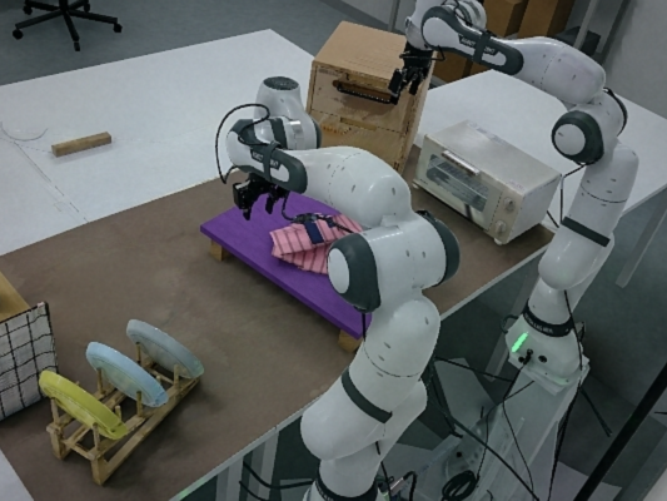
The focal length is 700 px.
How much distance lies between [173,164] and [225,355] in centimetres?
77.6

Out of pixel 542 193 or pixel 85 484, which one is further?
pixel 542 193

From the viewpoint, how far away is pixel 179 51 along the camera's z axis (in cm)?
272.0

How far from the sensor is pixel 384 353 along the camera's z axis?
108.1 centimetres

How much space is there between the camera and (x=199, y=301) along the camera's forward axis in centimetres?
171.3

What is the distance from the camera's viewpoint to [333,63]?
2.076 meters

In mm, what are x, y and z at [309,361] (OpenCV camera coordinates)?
(-55, 255, 1618)

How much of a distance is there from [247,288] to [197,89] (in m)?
1.038

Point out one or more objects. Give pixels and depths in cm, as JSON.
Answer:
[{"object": "wooden plate rack", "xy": [98, 454], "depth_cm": 125.3}, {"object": "grey plate", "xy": [169, 347], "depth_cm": 136.8}, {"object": "blue plate", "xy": [114, 365], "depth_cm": 127.3}, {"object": "yellow plate", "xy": [88, 412], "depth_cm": 118.3}, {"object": "white toaster oven", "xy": [471, 187], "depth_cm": 206.3}]

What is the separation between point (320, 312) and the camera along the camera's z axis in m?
1.625

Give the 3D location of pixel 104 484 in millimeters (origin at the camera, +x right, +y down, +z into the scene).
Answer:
(-429, 437, 1316)

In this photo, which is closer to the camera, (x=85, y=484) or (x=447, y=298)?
(x=85, y=484)

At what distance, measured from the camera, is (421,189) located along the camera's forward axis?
7.307 ft

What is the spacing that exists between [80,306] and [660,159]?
2.103m

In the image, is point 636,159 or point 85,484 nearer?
point 85,484

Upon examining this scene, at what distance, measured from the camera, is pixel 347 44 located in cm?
219.3

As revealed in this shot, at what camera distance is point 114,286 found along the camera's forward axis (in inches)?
67.34

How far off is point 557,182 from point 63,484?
4.996ft
